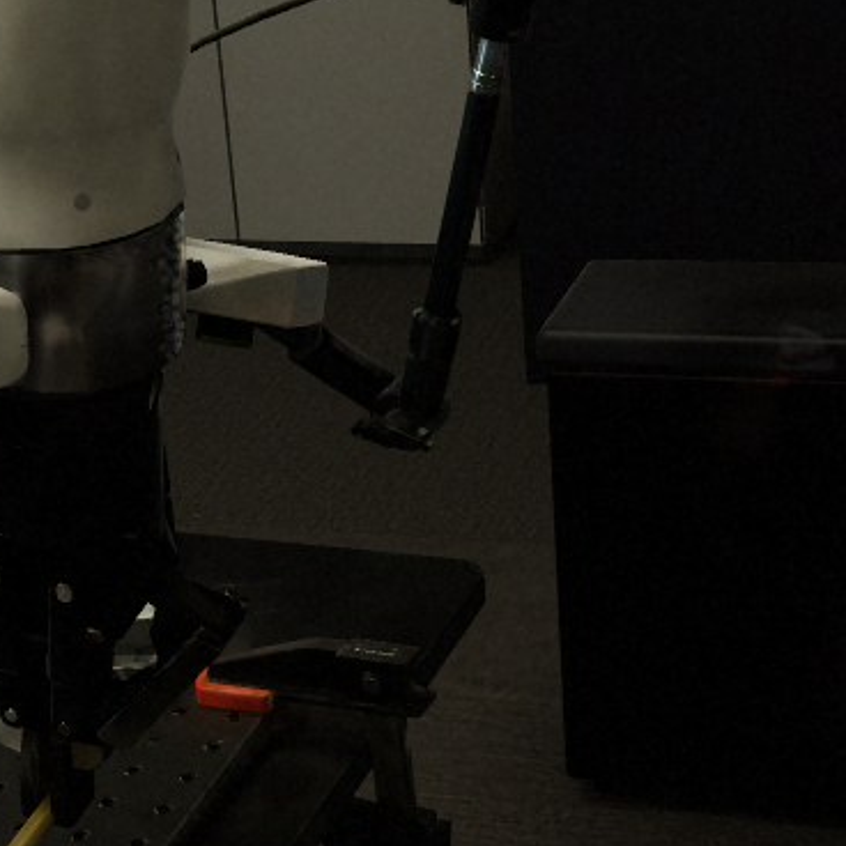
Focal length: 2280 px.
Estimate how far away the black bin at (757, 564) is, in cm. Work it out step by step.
Physical span: about 52.4 cm
Edges: (714, 792), (723, 262)
Span in the image = sqrt((723 - 714)^2 + (792 - 262)^2) = 530 px
Depth = focal length * physical span / span in the image = 2280 * 52.4 / 530 = 225.4 cm
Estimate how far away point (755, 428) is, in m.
2.099
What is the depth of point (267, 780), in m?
0.961
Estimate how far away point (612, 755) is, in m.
2.294
